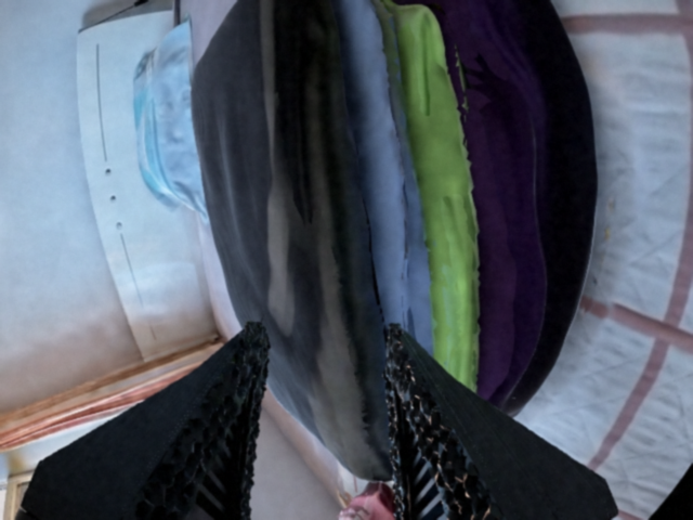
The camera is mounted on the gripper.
What is the depth value of the folded purple garment at (512,204)?
=> 12.9 centimetres
Find the depth of the spot at pixel (376,183).
=> 14.3 centimetres
What's the distance from my viewpoint to the spot at pixel (586,296)?
=> 15.8 centimetres
What is the depth value of the spot at pixel (369,107)?
=> 13.1 centimetres
